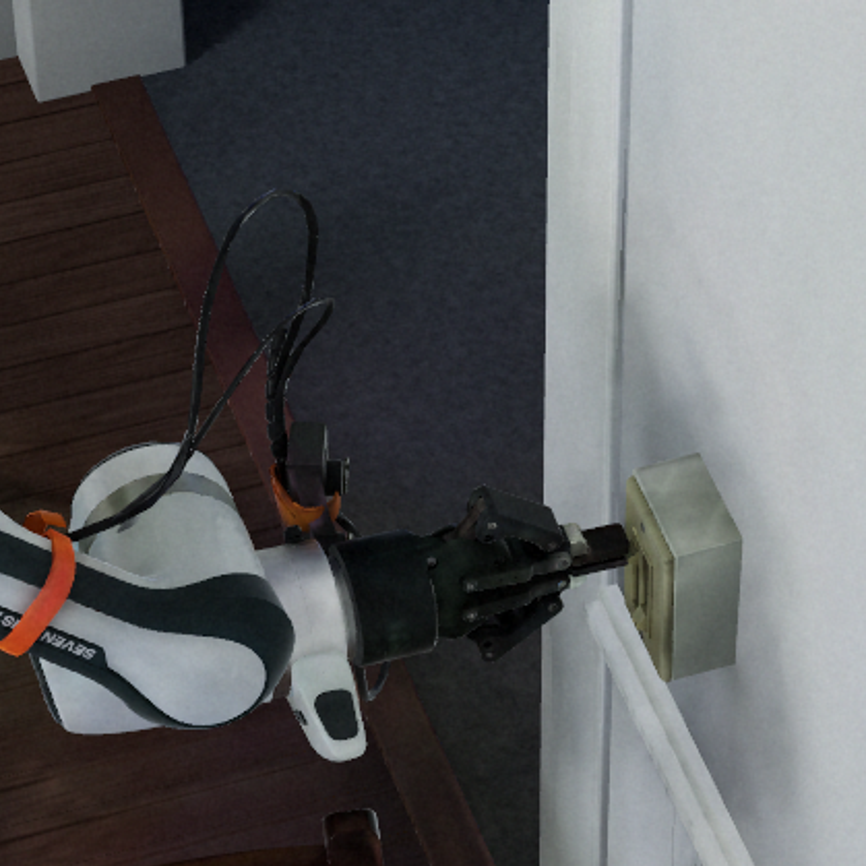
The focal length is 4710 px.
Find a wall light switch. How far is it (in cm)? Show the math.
Pixel: (695, 590)
Opposite edges: (683, 457), (683, 677)
Size in pixels = 677 - 457 = 220 px
True size ≈ 13.5 cm
Depth = focal length * true size / size in pixels = 4710 * 13.5 / 220 = 289.0 cm
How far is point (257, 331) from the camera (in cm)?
457.1
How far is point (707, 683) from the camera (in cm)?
292.6
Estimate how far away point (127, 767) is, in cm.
419.1
